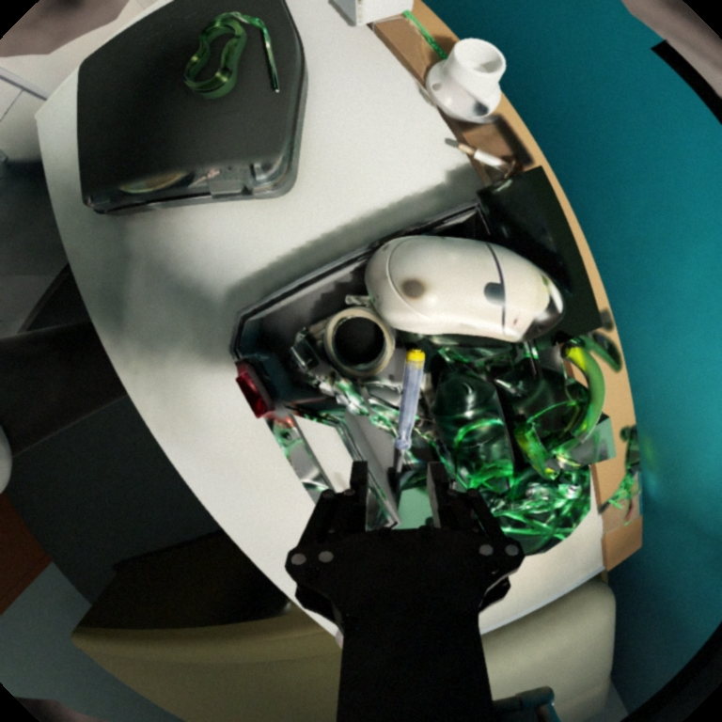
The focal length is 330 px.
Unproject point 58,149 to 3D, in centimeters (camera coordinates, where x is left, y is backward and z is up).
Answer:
(36.2, -22.1, 25.2)

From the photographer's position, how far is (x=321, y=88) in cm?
21.8

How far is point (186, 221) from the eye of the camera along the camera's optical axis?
244 mm

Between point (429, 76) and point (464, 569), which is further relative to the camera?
point (429, 76)

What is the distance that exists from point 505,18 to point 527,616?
81.1 centimetres

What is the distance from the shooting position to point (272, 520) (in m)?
0.303

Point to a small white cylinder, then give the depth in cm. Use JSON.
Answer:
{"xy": [475, 152], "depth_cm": 20.9}

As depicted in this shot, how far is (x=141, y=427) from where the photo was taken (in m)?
1.095

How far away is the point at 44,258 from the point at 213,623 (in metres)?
1.237

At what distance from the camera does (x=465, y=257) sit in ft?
0.599

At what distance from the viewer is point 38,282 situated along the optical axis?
2.579 ft

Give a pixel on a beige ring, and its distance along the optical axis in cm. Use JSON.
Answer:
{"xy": [350, 372], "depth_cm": 23.2}

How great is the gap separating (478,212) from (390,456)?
205mm

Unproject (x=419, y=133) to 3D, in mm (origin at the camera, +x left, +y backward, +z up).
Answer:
(-48, -227, 187)

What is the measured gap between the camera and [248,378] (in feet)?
0.681

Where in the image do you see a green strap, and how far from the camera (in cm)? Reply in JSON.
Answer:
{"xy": [222, 83], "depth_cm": 16.3}

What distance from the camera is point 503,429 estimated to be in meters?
0.228

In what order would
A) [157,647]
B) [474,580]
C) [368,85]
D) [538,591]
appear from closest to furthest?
[474,580] → [368,85] → [538,591] → [157,647]

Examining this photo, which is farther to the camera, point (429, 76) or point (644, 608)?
point (644, 608)

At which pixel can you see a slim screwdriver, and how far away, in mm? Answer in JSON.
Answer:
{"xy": [401, 438], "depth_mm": 257}

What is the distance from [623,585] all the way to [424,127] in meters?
0.942
